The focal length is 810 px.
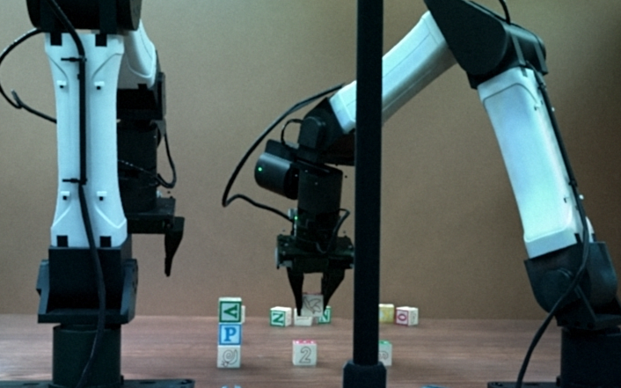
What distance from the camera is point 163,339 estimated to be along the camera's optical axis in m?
1.289

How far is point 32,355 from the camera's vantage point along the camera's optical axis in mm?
1129

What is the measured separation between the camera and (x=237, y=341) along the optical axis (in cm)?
108.0

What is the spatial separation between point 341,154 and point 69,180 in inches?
16.06

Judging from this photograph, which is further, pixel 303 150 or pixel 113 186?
pixel 303 150

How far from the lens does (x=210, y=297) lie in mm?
1549

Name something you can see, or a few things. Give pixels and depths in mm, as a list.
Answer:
- cube [309, 310]: 1101 mm

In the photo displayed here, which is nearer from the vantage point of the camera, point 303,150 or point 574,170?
point 303,150

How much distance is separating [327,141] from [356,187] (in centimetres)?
27.6

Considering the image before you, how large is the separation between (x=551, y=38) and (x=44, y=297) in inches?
47.46

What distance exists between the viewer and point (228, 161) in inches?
61.17

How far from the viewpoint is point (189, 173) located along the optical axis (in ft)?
5.072

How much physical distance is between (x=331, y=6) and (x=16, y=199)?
699mm

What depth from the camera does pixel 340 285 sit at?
5.167ft

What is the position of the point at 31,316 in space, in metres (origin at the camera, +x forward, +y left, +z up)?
(1.495, 0.513, -0.225)

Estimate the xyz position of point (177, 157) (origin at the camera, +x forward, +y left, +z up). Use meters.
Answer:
(1.544, 0.253, 0.070)

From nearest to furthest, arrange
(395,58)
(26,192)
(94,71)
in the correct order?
(94,71)
(395,58)
(26,192)

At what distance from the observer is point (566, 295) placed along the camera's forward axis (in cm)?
77.0
